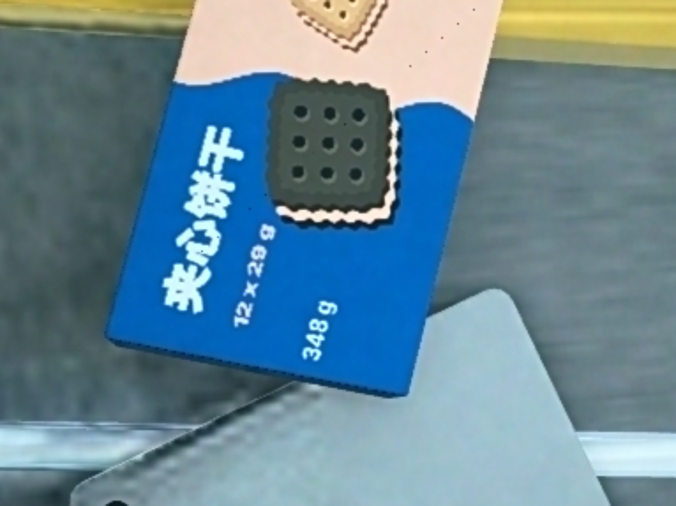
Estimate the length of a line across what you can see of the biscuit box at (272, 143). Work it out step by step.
True size: about 13.9 cm
Edges: (164, 114), (457, 193)
Size in pixels = sqrt((457 - 164)^2 + (193 - 114)^2) = 303 px
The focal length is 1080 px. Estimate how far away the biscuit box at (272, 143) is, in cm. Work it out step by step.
Depth = focal length * true size / size in pixels = 1080 * 13.9 / 303 = 49.5 cm
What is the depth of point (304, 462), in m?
0.551
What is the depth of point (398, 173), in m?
0.509
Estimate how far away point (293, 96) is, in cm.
50.0
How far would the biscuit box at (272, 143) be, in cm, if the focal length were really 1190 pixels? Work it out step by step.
Depth = focal length * true size / size in pixels = 1190 * 13.9 / 303 = 54.6 cm
